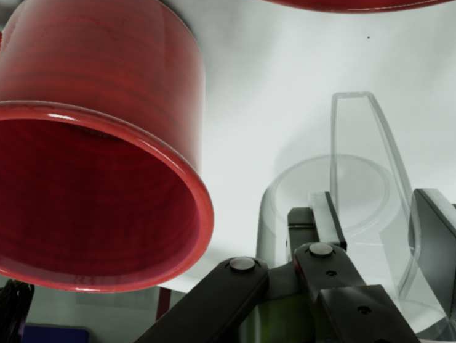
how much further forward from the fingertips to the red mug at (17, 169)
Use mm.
44

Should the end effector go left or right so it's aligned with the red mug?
left

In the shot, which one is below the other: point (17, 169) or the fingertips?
the fingertips

